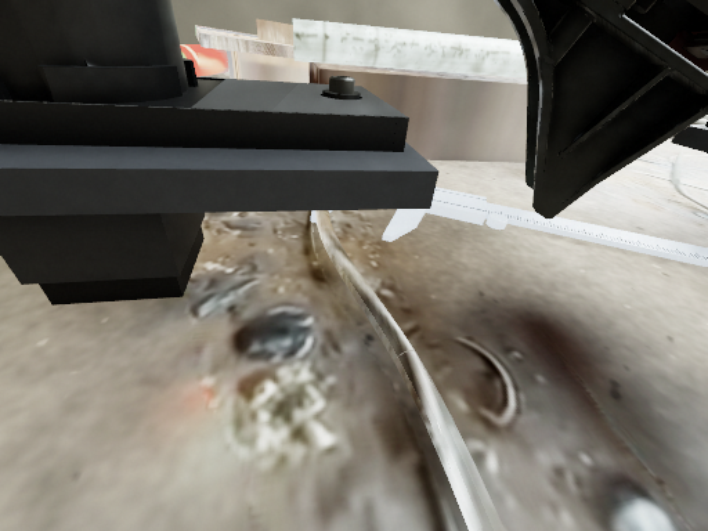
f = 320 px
Prompt: Range to the silver vernier caliper near (404, 217), in inches? A rough figure will do. Format: JSON
Response: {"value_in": 8}

Prompt: Along the viewing direction, how far away is the spot at pixel (248, 163), in inches? A rough figure will do. Format: JSON
Response: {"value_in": 3}

Prompt: Guess how far the spot at pixel (152, 155) is from the lens. Report lengths in inches. A rough figure will do. Format: JSON
Response: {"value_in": 3}

Prompt: Of the spot at pixel (499, 50) and the spot at pixel (263, 123), which sits deeper in the scene? Format: JSON
Response: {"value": "spot at pixel (499, 50)"}

Prompt: Is the spot at pixel (43, 231) located more distant from the camera compared to the spot at pixel (596, 65)? Format: JSON
Response: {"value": false}

Prompt: Compute the depth of the spot at pixel (383, 144) in camera coordinates. Report lengths in inches. A rough figure will do. Format: JSON
Response: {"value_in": 4}

Prompt: Work out how far the spot at pixel (596, 65) is from the silver vernier caliper near (404, 217). Report lengths in inches. A rough figure will do. Format: JSON
Response: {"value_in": 4}

Prompt: Distance from the spot at pixel (43, 231) to the spot at pixel (263, 123), in inches? A rough figure will do. Format: JSON
Response: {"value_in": 3}

